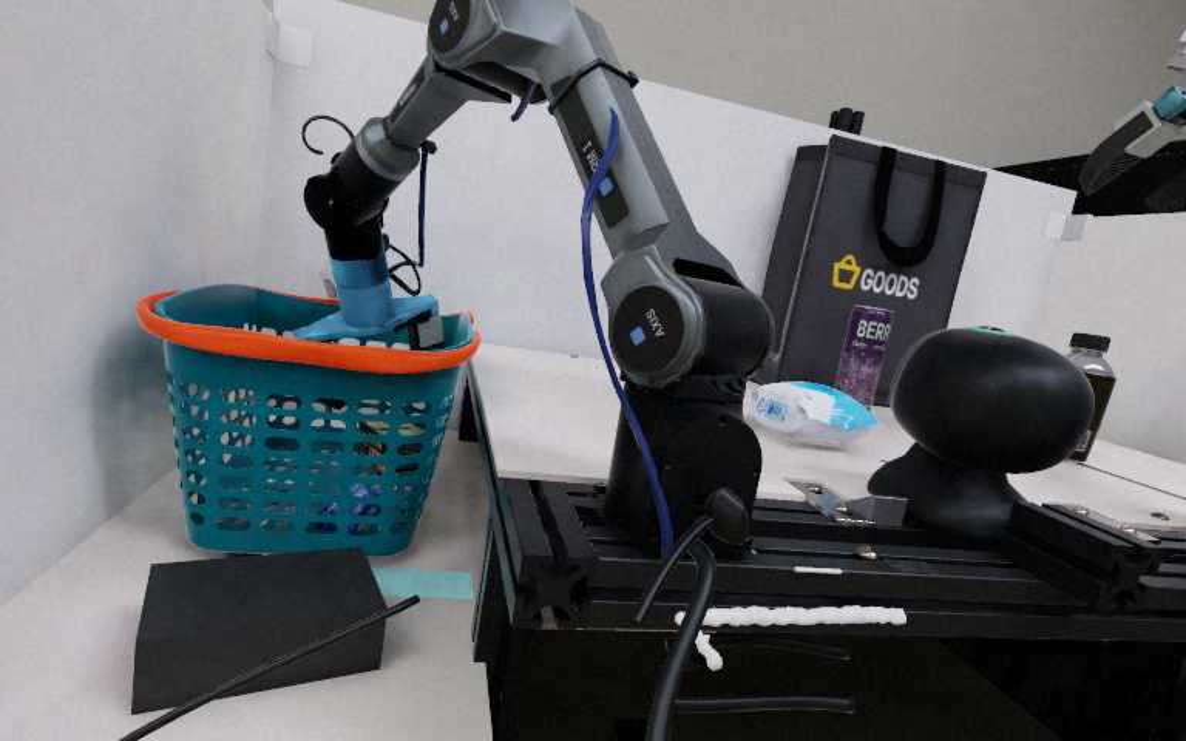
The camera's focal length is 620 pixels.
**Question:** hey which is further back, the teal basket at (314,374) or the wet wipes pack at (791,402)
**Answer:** wet wipes pack

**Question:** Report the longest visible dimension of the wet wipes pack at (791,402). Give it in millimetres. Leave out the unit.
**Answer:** 137

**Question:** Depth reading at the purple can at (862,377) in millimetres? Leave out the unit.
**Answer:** 885

